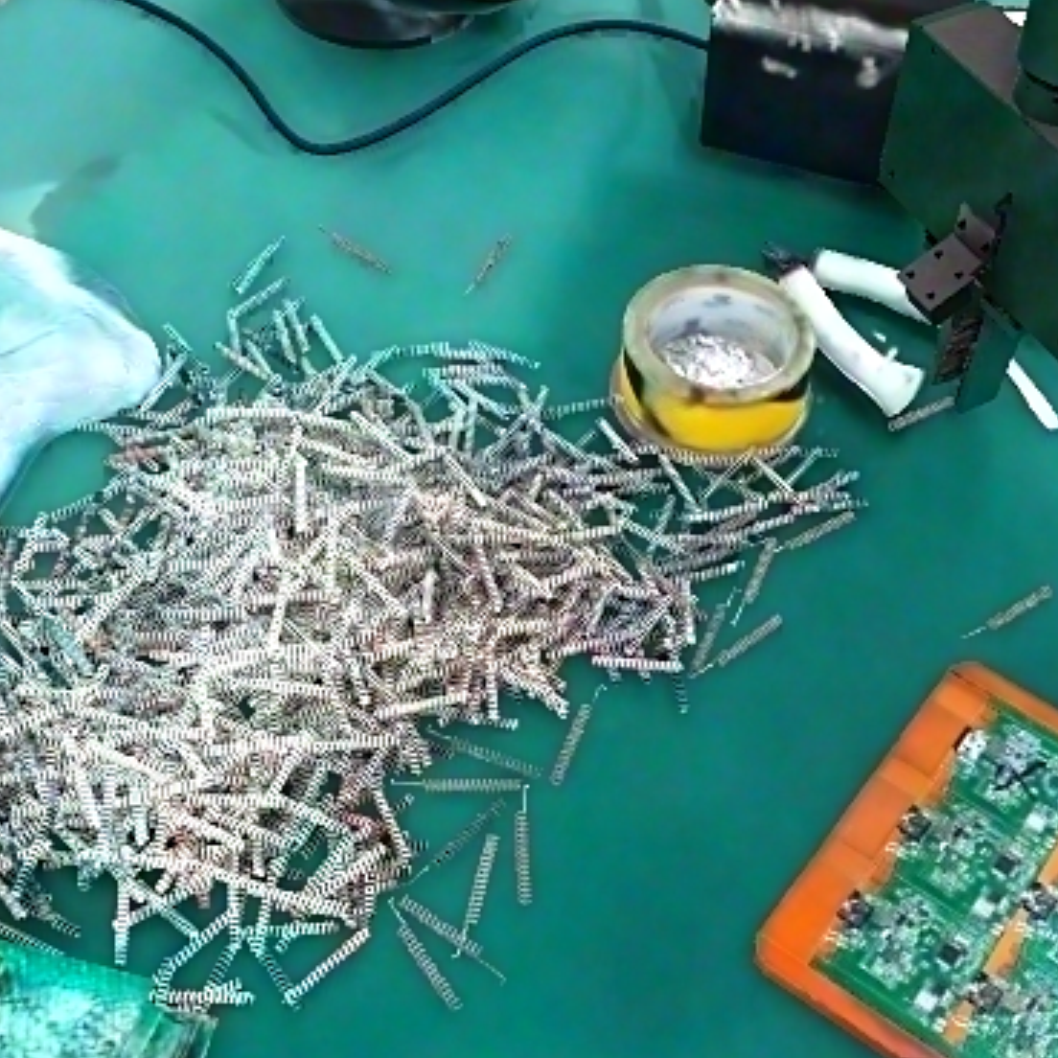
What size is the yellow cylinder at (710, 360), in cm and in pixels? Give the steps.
Real size ≈ 9.3 cm
Endpoints: (621, 353), (810, 368)
Apparent size = √((810 − 621)² + (368 − 353)²) = 190 px
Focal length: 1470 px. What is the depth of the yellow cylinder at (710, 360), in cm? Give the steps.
Distance from the camera = focal length × real size ÷ apparent size = 1470 × 9.3 ÷ 190 = 72.0 cm
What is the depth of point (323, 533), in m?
0.651
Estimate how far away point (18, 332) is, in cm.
73.7
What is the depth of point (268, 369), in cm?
75.0
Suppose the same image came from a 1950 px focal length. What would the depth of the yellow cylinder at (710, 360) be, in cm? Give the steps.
Distance from the camera = focal length × real size ÷ apparent size = 1950 × 9.3 ÷ 190 = 95.4 cm
